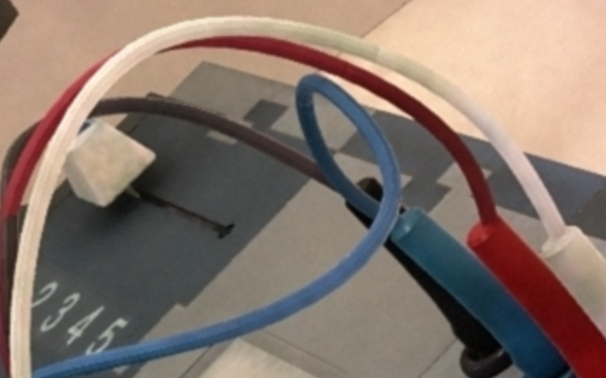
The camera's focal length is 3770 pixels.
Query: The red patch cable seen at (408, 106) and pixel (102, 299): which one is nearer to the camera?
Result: The red patch cable seen at (408, 106).
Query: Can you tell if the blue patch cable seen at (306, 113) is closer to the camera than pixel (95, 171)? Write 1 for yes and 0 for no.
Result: 1
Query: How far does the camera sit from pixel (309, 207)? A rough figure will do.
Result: Around 25 inches.
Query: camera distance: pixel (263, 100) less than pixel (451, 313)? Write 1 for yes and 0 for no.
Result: 0
